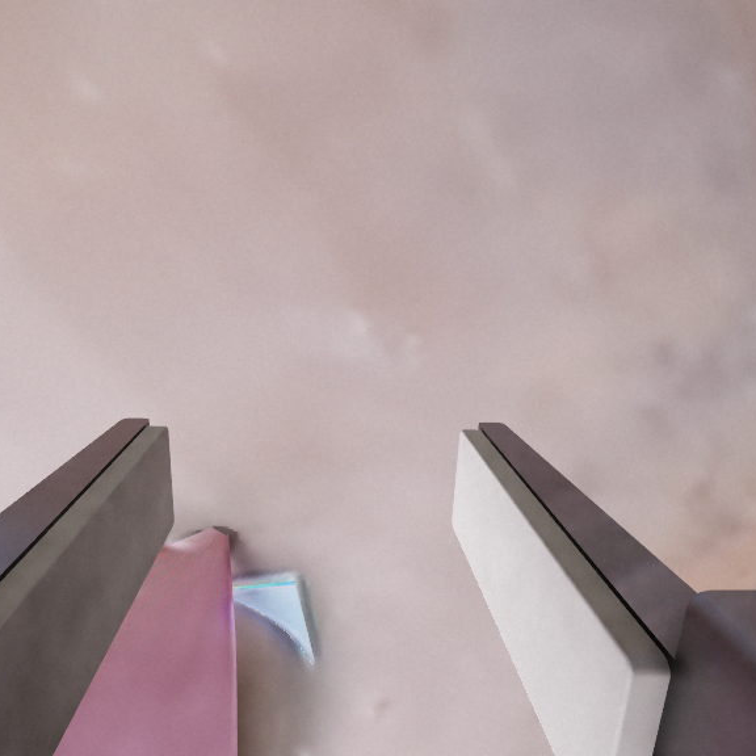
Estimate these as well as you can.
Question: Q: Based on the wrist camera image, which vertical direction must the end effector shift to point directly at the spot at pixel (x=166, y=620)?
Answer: down

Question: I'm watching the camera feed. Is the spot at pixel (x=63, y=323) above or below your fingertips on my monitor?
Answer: above

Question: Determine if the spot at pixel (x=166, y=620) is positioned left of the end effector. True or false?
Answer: true

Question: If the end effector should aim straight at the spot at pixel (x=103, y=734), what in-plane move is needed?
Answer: 84 mm left, 145 mm down

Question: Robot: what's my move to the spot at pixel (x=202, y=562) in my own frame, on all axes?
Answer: 51 mm left, 95 mm down, 117 mm forward

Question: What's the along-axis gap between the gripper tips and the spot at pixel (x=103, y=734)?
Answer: 81 mm

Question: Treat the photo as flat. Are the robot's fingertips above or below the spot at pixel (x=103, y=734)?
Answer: above

